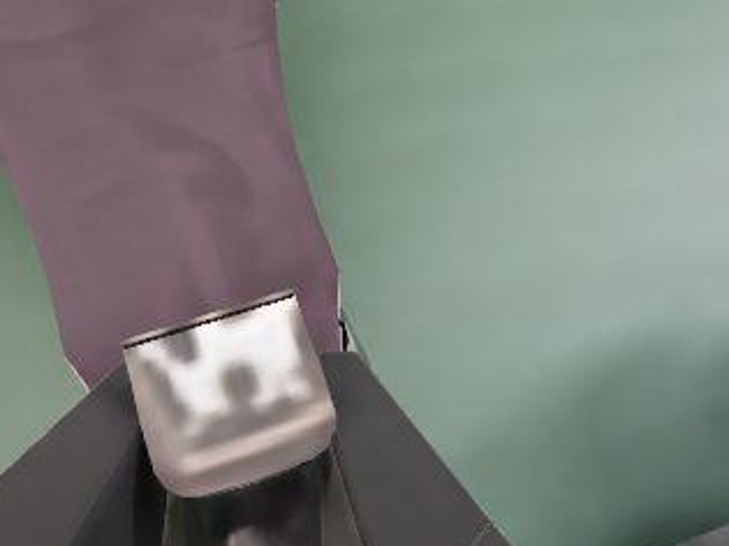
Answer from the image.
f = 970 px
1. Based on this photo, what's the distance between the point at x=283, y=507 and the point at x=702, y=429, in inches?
~5 inches
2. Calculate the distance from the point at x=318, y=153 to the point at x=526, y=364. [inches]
~3 inches
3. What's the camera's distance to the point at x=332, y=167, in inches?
~9 inches
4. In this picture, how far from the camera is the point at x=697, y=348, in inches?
~8 inches
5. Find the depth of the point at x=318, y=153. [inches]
~9 inches
